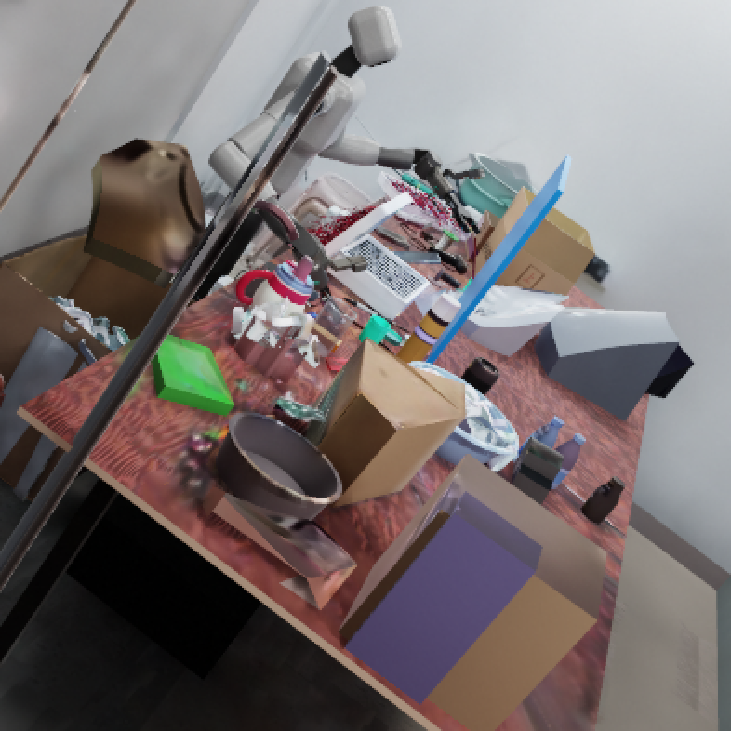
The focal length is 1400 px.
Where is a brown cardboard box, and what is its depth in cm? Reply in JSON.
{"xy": [398, 425], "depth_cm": 275.8}
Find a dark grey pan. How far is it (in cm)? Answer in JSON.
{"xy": [281, 471], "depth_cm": 283.7}
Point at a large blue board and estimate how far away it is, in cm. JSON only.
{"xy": [478, 291], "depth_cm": 386.8}
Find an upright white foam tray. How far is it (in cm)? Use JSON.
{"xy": [359, 227], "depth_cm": 407.2}
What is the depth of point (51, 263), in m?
3.690
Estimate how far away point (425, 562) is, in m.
2.352
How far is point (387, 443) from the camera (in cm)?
275.7
